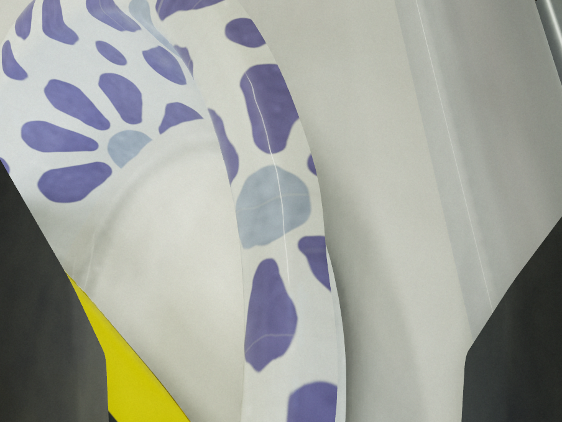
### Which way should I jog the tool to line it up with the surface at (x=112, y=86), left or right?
Left.

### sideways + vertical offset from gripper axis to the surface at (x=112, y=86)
Left: 3.2 cm; up: 2.8 cm.

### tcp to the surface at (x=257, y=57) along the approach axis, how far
2.3 cm.

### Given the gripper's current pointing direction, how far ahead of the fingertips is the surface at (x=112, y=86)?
8.7 cm.

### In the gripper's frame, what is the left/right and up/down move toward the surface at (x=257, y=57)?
Left: 0.3 cm; up: 3.6 cm.

